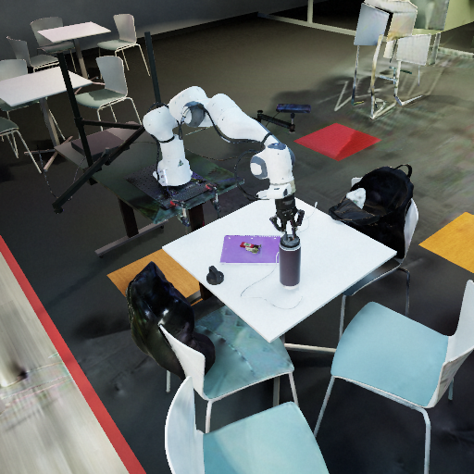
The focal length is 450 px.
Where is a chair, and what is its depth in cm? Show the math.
Location: (389, 343)
Edges: (338, 341), (453, 378)
Size in the image = √((453 − 338)² + (378 − 341)²) = 121 px
Actual size ≈ 47.7 cm
Depth = focal length × actual size / size in the image = 450 × 47.7 / 121 = 177.4 cm
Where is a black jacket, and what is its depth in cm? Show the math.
Location: (143, 301)
Edges: (141, 350), (191, 306)
Size in the image = √((191 − 141)² + (350 − 306)²) = 67 px
Actual size ≈ 24.2 cm
Depth = focal length × actual size / size in the image = 450 × 24.2 / 67 = 162.5 cm
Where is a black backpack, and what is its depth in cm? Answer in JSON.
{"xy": [378, 185], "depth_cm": 233.9}
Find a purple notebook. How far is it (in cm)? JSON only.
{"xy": [229, 248], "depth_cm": 204.4}
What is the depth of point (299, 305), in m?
1.744
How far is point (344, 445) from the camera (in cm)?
204.3
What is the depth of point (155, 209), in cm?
217.4
